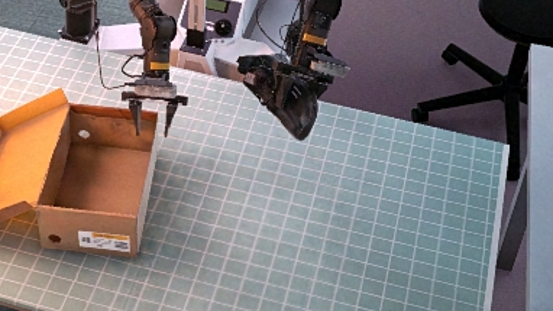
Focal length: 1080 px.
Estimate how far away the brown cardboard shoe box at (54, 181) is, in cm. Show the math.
True size: about 33.9 cm
Edge pixels: (42, 247), (69, 102)
Size in pixels = sqrt((69 - 42)^2 + (247 - 102)^2) = 147 px
Distance from the camera = focal length * true size / size in pixels = 1080 * 33.9 / 147 = 249.1 cm
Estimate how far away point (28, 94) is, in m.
2.650
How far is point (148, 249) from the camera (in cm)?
227.3
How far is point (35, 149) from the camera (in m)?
2.371
